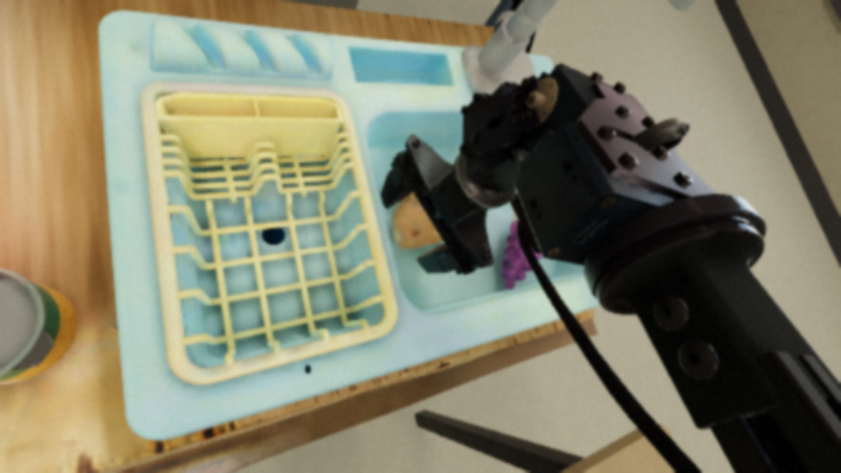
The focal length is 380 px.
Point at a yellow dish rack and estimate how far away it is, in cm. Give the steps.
Location: (193, 109)
Opposite edges: (254, 85), (285, 364)
Size in the image = √((285 - 254)² + (364 - 85)²) = 281 px
True size ≈ 18.1 cm
Depth = focal length × true size / size in the image = 380 × 18.1 / 281 = 24.5 cm
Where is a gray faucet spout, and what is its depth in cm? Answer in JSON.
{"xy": [516, 27], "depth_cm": 30.2}
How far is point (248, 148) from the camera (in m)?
0.269
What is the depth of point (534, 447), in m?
0.644
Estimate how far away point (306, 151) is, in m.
0.291
